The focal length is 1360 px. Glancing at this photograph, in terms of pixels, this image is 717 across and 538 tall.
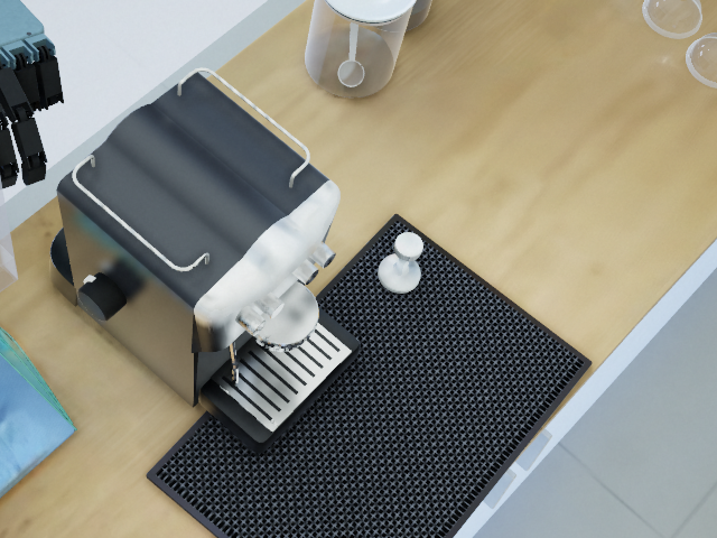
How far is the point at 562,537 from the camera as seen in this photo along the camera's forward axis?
2364 millimetres

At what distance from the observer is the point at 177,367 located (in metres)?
1.445

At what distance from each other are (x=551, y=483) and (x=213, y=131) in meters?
1.273

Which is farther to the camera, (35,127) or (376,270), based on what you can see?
(376,270)

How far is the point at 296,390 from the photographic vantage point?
148.5 cm

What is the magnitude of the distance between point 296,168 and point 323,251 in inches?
3.43

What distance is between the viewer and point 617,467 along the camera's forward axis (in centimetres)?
243.8

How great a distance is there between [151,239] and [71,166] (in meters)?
1.348

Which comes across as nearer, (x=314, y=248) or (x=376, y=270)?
(x=314, y=248)

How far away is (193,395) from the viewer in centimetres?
147.7

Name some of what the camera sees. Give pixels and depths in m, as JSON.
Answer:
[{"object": "clear domed cup lid", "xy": [709, 66], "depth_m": 1.802}, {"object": "coffee tamper", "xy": [403, 280], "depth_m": 1.600}, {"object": "black coffee machine", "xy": [217, 244], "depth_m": 1.291}, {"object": "clear canister", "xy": [350, 61], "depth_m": 1.664}]

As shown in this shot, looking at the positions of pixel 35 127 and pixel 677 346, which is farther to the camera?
pixel 677 346

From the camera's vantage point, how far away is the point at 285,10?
281.5 centimetres

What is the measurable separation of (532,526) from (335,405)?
94.5cm

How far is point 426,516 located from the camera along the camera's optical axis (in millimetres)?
1484

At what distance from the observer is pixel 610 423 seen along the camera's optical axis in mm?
2476

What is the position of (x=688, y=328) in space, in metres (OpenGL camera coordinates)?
(0.625, -0.114, -2.588)

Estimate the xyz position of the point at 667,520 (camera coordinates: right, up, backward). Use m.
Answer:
(0.544, -0.443, -2.403)
